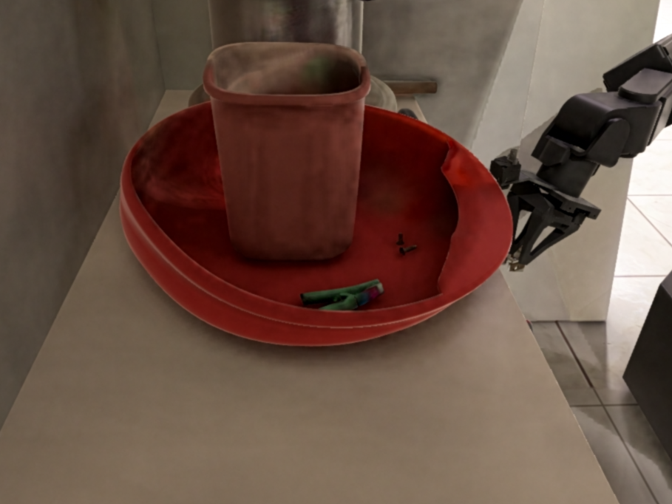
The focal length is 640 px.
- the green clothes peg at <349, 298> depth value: 47.6 centimetres
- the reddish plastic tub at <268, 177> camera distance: 50.2 centimetres
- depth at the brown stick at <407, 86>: 86.9 centimetres
